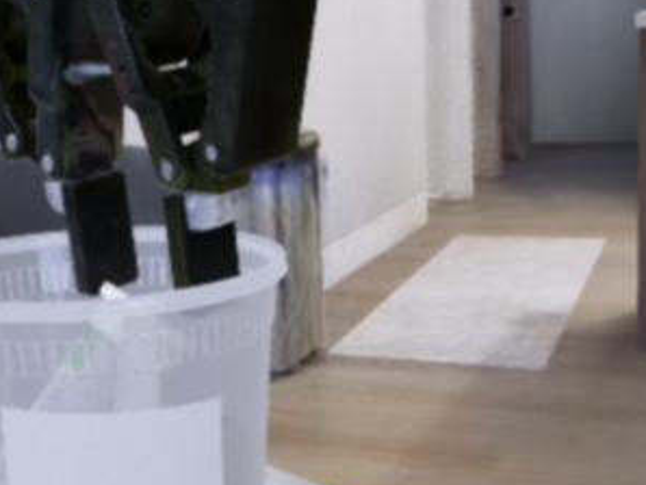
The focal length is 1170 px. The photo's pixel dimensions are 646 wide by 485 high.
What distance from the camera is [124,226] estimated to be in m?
0.374

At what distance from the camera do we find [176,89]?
1.054 ft

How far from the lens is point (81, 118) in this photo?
1.161 ft

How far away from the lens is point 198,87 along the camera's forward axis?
0.329 m

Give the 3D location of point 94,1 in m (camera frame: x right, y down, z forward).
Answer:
(-0.063, -0.067, 0.316)

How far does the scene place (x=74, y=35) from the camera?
1.105 feet

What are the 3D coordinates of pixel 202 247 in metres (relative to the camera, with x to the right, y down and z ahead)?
(-0.035, 0.002, 0.335)

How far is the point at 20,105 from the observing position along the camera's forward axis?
378 millimetres

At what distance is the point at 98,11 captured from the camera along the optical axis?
12.45 inches

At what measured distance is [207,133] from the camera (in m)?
0.307

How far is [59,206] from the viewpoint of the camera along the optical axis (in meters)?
0.368
